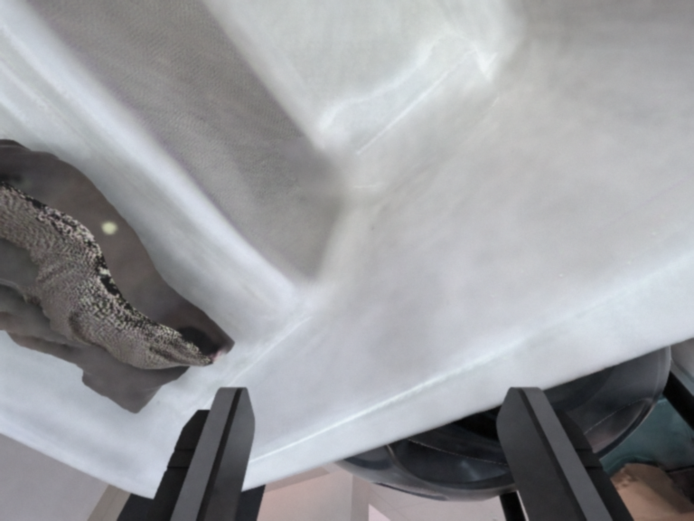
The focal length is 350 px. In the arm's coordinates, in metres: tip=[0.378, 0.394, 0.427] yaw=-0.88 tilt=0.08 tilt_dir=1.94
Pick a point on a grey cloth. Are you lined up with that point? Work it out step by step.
Grey cloth: at (85, 305)
Spot straight below the gripper: (377, 133)
Gap right in the image ≈ -0.155 m
Gap up in the image ≈ -0.034 m
Image right, in the arm's axes = (cos(yaw), sin(yaw)) = (cos(-0.88), sin(-0.88)) = (0.637, -0.771)
Image up, in the arm's axes = (-sin(yaw), cos(yaw)) = (0.771, 0.637)
Move = gap right × image right + gap up × image up = -0.155 × (0.637, -0.771) + (-0.034) × (0.771, 0.637) = (-0.125, 0.098) m
New position = tip + move = (0.378, 0.394) + (-0.125, 0.098) = (0.253, 0.492) m
Distance to move = √((-0.125)² + 0.098²) = 0.159 m
Lined up (within 0.02 m)? 0.159 ≥ 0.02, so no
